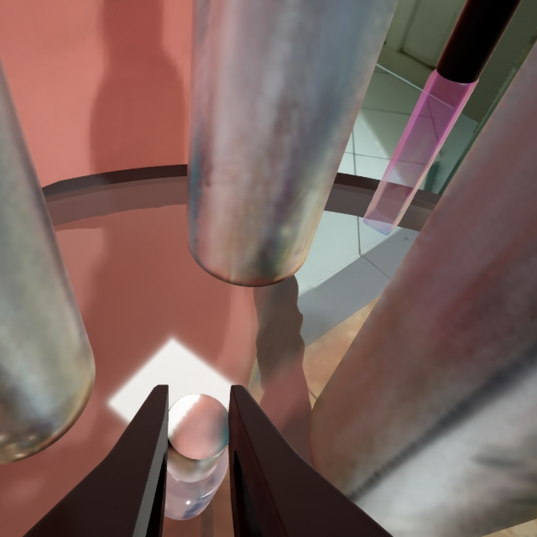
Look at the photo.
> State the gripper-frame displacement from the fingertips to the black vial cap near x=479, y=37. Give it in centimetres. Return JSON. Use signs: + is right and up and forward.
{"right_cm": 10.9, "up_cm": 8.1, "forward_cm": 10.4}
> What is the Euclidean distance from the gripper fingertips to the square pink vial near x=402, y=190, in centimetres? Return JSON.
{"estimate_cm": 17.2}
